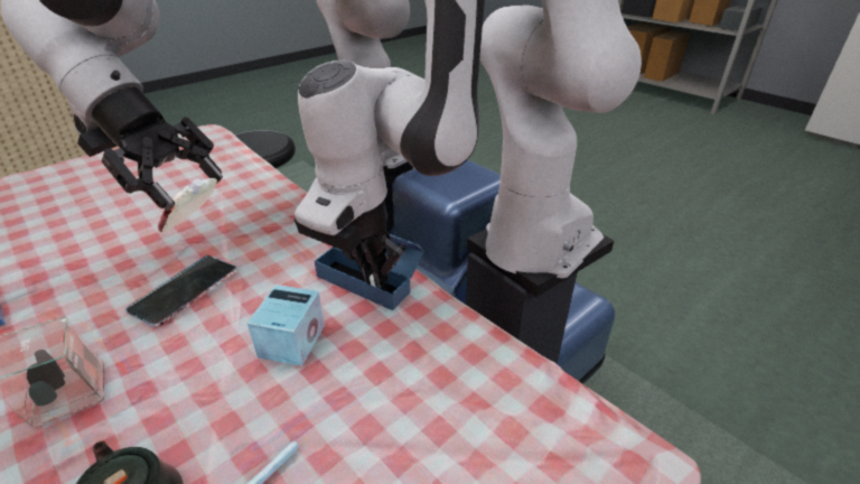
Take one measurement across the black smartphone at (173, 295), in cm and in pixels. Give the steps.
Real size ≈ 15.9 cm
Opposite edges: (139, 319), (225, 262)
Apparent size = √((225 - 139)² + (319 - 262)²) = 103 px
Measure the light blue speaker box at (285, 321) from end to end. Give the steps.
Real size ≈ 10.5 cm
Opposite edges: (278, 361), (293, 286)
Apparent size = √((293 - 278)² + (361 - 286)²) = 76 px
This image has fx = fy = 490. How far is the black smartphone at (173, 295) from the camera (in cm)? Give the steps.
Distance from the camera = focal length · real size / apparent size = 490 · 15.9 / 103 = 75.6 cm
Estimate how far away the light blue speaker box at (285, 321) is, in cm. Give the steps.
Distance from the camera = focal length · real size / apparent size = 490 · 10.5 / 76 = 67.7 cm
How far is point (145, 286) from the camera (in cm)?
82.1
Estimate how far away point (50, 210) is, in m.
1.019
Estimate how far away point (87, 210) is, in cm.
101.9
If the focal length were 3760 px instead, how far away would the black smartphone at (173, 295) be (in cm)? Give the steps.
Distance from the camera = focal length · real size / apparent size = 3760 · 15.9 / 103 = 580.4 cm
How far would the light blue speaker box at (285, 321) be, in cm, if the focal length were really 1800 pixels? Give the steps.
Distance from the camera = focal length · real size / apparent size = 1800 · 10.5 / 76 = 248.7 cm
